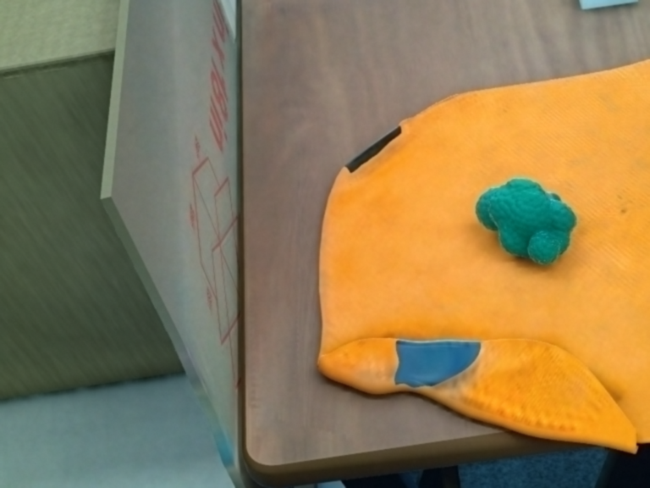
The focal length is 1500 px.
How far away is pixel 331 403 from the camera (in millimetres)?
754

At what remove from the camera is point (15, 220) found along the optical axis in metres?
0.853

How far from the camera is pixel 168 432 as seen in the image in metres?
0.911

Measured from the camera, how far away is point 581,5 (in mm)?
965

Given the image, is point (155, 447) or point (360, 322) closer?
point (360, 322)

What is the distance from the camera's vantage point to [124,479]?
2.917 ft

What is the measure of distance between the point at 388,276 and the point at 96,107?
18.2 centimetres

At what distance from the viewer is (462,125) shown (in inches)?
35.25

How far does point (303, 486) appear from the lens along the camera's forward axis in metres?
0.862

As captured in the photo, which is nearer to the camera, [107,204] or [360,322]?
[107,204]

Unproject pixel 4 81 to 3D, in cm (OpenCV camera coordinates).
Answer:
(-16.9, -8.6, 78.9)

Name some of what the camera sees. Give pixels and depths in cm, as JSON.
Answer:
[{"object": "green broccoli", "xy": [522, 210], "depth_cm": 77.9}]

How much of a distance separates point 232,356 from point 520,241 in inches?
6.45

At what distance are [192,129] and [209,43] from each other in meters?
0.121

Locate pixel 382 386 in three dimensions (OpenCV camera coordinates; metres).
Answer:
(0.029, 0.071, 0.746)

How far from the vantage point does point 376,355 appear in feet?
2.484

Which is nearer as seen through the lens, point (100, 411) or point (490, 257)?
point (490, 257)

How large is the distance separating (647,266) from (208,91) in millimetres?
280
